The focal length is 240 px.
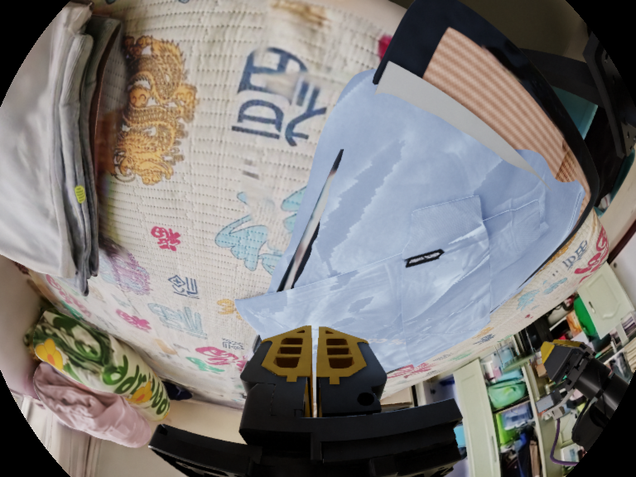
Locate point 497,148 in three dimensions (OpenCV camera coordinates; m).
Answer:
(0.171, -0.086, 0.169)

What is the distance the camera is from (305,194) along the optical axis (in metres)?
0.219

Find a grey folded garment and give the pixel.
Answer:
(73, 163)

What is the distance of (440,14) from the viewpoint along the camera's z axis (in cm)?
10.5

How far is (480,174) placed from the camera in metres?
0.186

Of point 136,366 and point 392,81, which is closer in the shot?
point 392,81

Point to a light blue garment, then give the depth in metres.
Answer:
[468, 222], 0.216 metres

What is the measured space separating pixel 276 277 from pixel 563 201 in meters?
0.421

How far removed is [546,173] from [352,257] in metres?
0.269

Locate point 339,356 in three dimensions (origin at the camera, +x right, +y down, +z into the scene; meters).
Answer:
(0.009, 0.052, 0.095)

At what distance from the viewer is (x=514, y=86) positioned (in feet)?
0.433

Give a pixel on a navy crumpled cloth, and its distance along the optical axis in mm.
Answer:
(179, 395), 1085 mm

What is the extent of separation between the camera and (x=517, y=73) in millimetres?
123

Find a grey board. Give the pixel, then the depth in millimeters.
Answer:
[465,121], 156 millimeters

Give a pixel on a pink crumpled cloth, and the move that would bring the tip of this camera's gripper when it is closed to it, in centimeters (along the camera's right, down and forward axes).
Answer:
(138, 432), offset (-89.1, 90.6, 50.3)

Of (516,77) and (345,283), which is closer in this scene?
(516,77)

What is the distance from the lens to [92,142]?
136mm

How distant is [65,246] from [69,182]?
0.107 metres

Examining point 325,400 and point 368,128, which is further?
point 368,128

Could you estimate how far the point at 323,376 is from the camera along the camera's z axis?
0.078m

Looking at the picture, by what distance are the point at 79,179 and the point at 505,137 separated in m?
0.413

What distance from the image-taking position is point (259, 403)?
6.1cm
